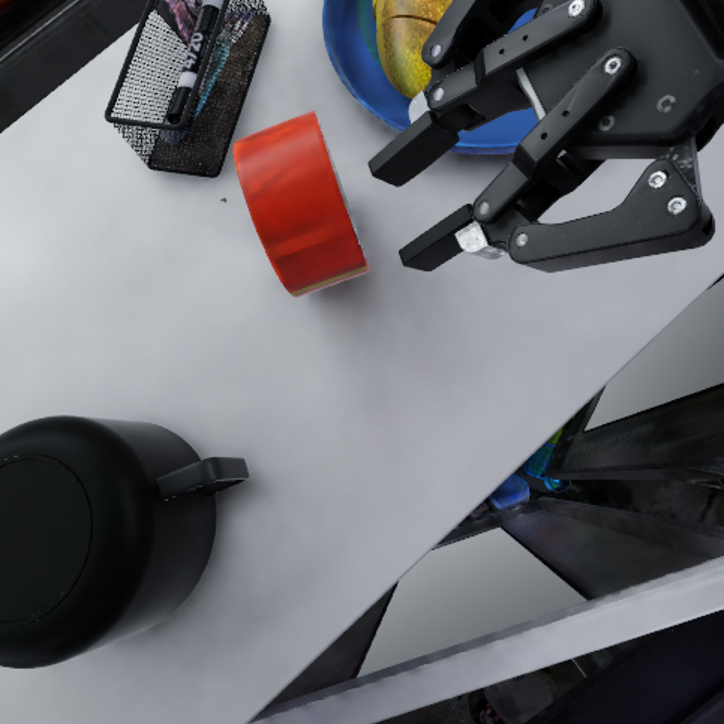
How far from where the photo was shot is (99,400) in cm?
36.5

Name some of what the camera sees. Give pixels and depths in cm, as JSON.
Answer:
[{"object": "red tape roll", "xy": [306, 206], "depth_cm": 26.9}, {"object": "black wire mesh holder", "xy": [110, 107], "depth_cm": 34.2}, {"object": "black mug", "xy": [72, 514], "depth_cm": 25.9}]

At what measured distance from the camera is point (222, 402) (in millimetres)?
352

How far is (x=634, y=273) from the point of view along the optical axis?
13.01 inches

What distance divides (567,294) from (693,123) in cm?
18.6

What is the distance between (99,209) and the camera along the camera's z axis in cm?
39.8

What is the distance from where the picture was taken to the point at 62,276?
39.0cm

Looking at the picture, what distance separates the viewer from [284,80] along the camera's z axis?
0.399 meters

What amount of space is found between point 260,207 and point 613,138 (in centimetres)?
16.8

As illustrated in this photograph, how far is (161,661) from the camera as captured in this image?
1.064ft

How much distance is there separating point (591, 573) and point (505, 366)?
1.023ft

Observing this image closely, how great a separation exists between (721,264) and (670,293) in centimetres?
3.5

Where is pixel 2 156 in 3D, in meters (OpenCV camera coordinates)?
(-0.295, -0.168, 0.423)

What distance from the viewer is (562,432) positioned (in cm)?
126.6

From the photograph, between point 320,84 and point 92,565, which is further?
point 320,84

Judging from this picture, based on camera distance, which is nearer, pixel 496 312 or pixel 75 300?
pixel 496 312

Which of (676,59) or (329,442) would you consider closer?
(676,59)

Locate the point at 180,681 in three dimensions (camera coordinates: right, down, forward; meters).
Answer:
(-0.104, 0.181, 0.320)
